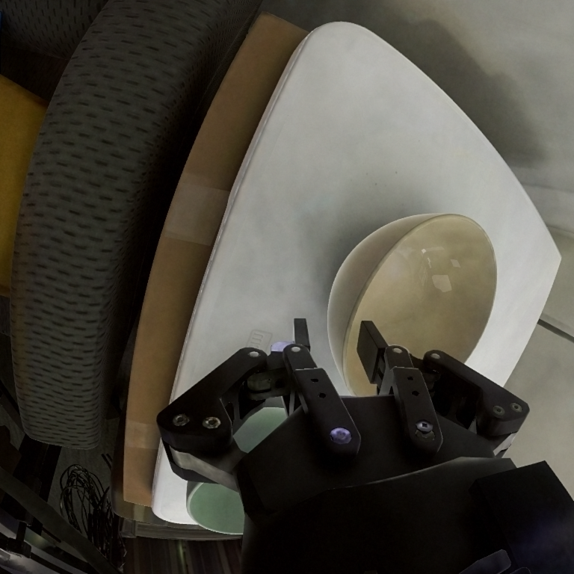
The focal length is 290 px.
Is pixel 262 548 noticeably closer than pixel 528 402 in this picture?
Yes

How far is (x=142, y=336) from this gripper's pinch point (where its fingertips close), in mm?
167

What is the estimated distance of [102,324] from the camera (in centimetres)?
24.0

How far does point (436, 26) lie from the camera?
264 millimetres

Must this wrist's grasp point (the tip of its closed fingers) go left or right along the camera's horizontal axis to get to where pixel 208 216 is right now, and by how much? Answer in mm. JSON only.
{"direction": "left", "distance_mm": 89}

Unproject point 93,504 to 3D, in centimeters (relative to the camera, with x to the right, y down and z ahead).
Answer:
(-43.0, 48.3, 39.9)

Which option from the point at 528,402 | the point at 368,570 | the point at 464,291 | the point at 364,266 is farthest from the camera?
the point at 528,402

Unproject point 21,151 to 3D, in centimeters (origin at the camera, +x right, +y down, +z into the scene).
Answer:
(-29.5, -15.1, 19.2)

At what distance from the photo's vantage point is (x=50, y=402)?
0.746 feet

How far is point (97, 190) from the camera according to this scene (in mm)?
188

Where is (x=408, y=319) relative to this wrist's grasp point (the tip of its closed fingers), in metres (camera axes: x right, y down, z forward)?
(0.087, 0.002, 0.080)

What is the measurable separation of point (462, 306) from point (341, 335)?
0.469 ft

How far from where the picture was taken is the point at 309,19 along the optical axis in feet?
1.204

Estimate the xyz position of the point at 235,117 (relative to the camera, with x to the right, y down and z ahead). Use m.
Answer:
(-0.040, -0.132, 0.193)

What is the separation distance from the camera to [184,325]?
239mm

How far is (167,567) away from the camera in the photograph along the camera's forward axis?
58.2cm

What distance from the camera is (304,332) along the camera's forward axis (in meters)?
0.149

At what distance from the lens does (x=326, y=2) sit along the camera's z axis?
0.306 metres

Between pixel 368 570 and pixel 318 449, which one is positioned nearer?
pixel 368 570

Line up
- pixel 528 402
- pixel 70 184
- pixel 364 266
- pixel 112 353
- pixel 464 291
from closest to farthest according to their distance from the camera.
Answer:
pixel 364 266, pixel 70 184, pixel 464 291, pixel 112 353, pixel 528 402

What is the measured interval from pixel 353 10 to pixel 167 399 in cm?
62.2

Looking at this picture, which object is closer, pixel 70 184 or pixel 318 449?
pixel 318 449

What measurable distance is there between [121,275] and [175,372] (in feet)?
0.390

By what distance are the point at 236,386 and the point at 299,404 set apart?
0.080ft

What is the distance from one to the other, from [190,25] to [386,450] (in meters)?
0.302

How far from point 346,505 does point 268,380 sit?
0.280 ft

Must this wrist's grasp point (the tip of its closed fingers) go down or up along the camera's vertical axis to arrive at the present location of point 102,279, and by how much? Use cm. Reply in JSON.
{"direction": "up", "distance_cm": 3.5}
